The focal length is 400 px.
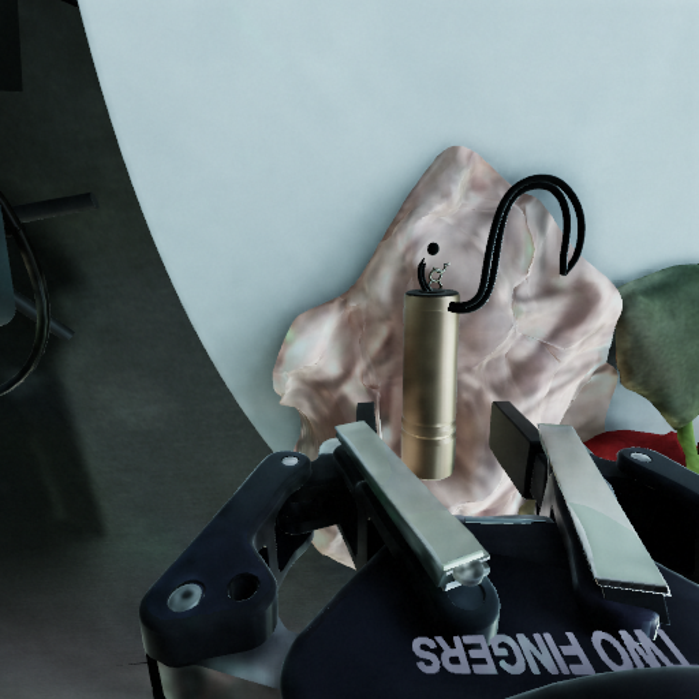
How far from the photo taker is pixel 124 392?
119.9 cm

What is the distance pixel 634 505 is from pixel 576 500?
4.6cm

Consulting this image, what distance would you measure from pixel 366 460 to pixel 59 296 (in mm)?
1224

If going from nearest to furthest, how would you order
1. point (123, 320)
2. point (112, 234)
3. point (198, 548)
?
point (198, 548) < point (112, 234) < point (123, 320)

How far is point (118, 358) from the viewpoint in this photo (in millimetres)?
1135

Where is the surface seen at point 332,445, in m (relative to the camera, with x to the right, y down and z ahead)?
(-0.006, 0.032, 0.132)

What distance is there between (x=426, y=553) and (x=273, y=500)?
43mm

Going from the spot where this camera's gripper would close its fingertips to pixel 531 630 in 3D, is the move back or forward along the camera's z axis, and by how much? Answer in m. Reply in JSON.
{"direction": "back", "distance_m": 0.101}

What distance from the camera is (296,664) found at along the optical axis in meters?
0.062

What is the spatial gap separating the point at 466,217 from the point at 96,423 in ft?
4.650

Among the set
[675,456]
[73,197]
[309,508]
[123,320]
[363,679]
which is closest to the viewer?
[363,679]

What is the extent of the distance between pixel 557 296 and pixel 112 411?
4.466ft

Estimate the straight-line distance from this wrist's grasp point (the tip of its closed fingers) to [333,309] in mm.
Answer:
74

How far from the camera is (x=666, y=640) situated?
5.3 centimetres

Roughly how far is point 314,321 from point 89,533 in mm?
1846

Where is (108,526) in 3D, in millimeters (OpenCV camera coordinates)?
(-932, 684, 1540)

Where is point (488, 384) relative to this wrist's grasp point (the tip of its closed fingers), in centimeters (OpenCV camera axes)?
(3.4, -1.3, 3.0)

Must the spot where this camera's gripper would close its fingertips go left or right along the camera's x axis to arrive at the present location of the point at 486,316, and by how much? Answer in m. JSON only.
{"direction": "right", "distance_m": 0.031}

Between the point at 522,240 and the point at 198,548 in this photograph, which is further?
the point at 522,240

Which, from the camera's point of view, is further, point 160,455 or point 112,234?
point 160,455

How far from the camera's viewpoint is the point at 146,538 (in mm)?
1575

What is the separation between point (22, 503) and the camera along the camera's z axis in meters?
1.479

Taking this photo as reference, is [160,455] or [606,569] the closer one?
[606,569]

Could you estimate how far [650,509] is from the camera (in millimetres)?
110

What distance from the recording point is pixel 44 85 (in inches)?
31.47

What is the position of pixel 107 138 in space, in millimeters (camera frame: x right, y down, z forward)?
(-515, -448, 846)

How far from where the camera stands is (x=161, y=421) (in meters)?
1.254
